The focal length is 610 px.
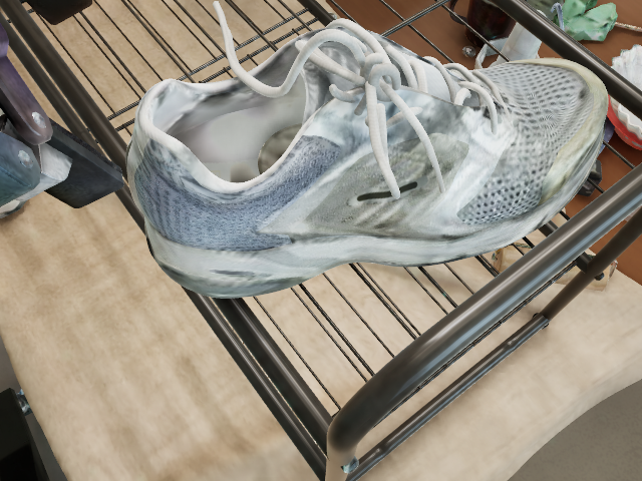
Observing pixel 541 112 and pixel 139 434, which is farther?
pixel 139 434

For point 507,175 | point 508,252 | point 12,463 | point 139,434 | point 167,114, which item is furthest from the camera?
point 12,463

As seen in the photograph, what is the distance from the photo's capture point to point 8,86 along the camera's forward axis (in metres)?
0.163

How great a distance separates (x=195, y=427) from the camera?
1.983 ft

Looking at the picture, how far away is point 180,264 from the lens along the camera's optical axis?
31.1 centimetres

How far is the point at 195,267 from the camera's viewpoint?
1.012 ft

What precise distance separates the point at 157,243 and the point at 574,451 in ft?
4.227

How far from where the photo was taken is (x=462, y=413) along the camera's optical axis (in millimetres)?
612

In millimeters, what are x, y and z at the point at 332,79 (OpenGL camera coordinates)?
(5, 72, -271)

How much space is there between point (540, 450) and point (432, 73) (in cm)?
124.5

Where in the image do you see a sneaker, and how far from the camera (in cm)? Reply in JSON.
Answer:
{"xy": [236, 187], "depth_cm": 26.6}

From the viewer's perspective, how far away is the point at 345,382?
0.625m

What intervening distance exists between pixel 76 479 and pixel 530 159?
0.515 meters

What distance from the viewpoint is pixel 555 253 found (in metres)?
0.238

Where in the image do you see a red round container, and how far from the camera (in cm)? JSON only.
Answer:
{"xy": [616, 122], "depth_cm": 72.3}

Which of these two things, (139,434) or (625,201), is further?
(139,434)

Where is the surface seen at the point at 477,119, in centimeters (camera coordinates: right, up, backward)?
(7.8, 6.0, -30.2)

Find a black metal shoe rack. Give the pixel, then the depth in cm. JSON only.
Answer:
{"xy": [444, 345], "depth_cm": 22.2}

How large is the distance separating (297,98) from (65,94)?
17.5 cm

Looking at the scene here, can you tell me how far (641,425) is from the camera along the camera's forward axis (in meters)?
1.355
